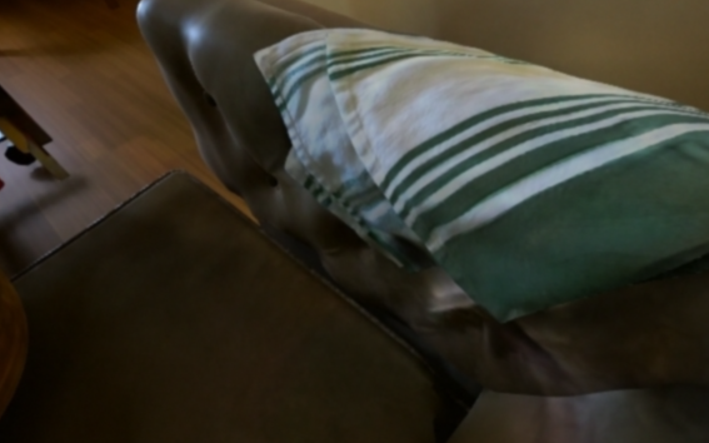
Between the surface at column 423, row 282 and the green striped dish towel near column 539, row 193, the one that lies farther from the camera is the surface at column 423, row 282.
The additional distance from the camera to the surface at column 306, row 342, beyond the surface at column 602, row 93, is 19.8 cm.
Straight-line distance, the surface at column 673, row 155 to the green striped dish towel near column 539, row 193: 6.1 cm.
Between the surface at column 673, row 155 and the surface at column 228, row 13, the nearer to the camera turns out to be the surface at column 673, row 155.
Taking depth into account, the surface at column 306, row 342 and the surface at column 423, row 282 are 16.0 cm apart.
